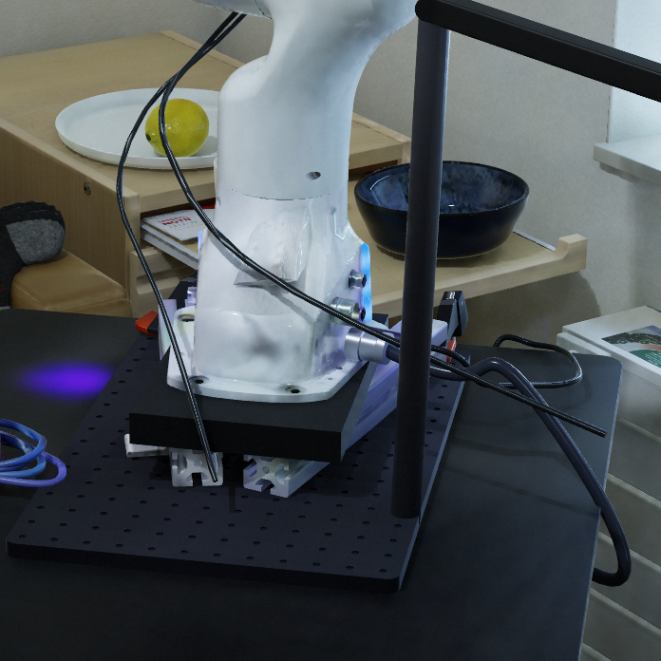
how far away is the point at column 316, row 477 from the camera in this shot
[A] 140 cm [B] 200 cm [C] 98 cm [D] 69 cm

B

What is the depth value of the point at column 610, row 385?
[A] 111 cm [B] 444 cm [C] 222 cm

C

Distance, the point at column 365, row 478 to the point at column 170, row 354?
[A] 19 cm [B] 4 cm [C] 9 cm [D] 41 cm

A

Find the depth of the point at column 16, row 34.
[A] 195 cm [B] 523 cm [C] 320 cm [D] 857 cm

C

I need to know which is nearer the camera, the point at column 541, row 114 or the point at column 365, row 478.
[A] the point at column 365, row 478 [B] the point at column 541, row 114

A

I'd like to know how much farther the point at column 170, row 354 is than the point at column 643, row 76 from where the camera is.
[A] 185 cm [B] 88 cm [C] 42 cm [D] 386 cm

C

